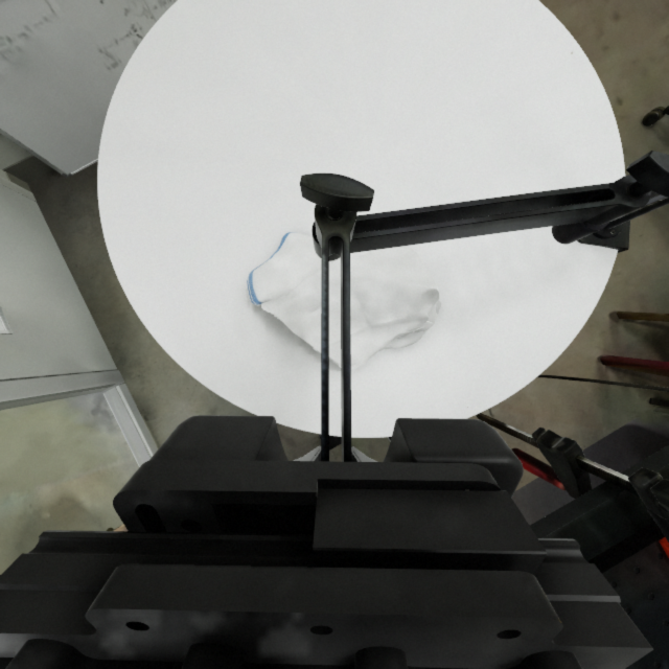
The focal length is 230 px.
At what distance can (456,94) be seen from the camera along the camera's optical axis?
0.41 meters

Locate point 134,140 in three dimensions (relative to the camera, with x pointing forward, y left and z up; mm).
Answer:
(393, 337, 327)

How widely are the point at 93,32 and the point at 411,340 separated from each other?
150.6cm

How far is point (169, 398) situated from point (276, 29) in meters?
1.23

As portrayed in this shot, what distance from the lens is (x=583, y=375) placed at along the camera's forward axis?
3.544 ft

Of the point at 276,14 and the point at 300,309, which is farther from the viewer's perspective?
the point at 276,14

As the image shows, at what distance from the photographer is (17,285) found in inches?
33.50

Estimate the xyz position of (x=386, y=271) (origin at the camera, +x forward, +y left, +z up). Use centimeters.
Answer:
(30.6, -6.8, 8.3)

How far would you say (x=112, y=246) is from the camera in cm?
38.1

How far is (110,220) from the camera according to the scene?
0.38 metres

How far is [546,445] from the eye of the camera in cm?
28.2

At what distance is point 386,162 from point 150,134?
1.320 feet

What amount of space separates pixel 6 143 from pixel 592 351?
271.2cm

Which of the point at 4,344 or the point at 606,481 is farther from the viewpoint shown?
the point at 4,344

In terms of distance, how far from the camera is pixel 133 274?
0.38 m

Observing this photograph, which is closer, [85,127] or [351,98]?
[351,98]

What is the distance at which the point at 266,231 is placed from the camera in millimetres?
387
